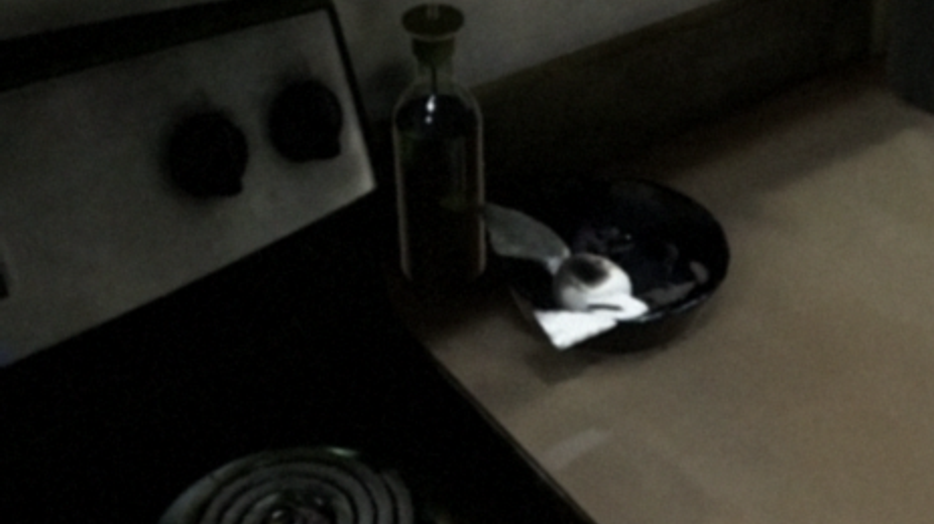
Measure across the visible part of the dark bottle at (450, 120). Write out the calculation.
Physical span ≈ 6.3 cm
Edges: (393, 122), (481, 119)
Span in the image = sqrt((481 - 393)^2 + (122 - 119)^2) = 88 px
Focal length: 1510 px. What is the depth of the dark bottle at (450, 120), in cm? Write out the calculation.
Distance from the camera = focal length * physical span / span in the image = 1510 * 6.3 / 88 = 108.1 cm
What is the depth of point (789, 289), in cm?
118.2
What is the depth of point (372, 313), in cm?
111.5
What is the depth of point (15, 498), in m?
0.973
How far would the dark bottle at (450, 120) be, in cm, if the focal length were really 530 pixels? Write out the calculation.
Distance from the camera = focal length * physical span / span in the image = 530 * 6.3 / 88 = 37.9 cm
